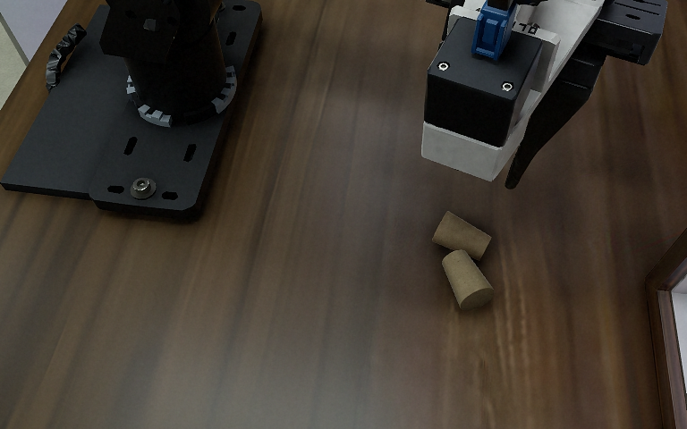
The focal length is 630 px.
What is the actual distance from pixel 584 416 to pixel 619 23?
0.200 m

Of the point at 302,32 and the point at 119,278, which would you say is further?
the point at 302,32

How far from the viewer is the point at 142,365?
347 millimetres

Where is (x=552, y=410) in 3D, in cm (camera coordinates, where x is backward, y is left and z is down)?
(-33.0, -11.0, 10.3)

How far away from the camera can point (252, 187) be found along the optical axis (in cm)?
41.3

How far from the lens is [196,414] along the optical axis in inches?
13.05

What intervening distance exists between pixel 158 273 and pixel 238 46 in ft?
0.599

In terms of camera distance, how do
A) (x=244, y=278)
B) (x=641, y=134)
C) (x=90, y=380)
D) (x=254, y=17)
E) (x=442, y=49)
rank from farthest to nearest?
(x=254, y=17) → (x=641, y=134) → (x=244, y=278) → (x=90, y=380) → (x=442, y=49)

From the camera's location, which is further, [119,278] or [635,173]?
[635,173]

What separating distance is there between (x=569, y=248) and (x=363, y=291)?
130 mm

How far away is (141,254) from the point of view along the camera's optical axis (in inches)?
15.19

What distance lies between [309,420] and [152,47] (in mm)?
222

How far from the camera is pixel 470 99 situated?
199mm

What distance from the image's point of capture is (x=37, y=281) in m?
0.376

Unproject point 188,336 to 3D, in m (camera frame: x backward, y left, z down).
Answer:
(-0.356, 0.088, 0.069)

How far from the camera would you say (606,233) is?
390mm

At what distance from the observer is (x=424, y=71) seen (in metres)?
0.471
